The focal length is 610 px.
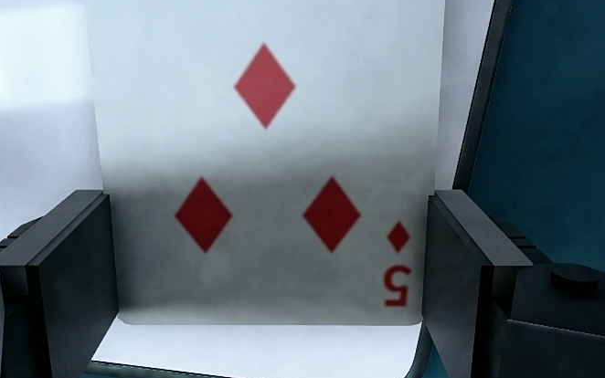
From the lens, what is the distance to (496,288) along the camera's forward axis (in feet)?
0.251

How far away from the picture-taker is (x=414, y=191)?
4.10 inches

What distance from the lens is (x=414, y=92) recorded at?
10.0 cm

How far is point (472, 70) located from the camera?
126 mm

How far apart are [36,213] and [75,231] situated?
5.0 cm

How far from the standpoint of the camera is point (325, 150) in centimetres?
10.2

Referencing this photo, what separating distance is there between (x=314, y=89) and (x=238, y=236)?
0.029 metres

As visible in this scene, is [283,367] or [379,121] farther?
[283,367]

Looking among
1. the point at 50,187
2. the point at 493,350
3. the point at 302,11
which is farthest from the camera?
the point at 50,187

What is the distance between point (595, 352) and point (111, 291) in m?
0.081

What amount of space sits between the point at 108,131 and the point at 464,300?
0.062 m

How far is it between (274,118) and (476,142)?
5.0 centimetres

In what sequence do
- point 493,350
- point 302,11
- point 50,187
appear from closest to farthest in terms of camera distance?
point 493,350, point 302,11, point 50,187

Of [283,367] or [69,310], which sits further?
[283,367]

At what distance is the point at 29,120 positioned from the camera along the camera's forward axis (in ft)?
0.412

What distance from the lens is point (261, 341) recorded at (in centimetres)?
14.1

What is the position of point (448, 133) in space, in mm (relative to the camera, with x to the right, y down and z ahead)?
(31, -12, 129)

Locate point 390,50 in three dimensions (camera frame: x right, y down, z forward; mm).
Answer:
(14, -22, 98)

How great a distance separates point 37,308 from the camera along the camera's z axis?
76 millimetres

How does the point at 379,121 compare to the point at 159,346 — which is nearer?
the point at 379,121

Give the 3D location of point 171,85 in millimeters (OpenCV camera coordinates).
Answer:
(-21, -17, 99)

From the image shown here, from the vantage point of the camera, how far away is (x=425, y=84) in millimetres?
100
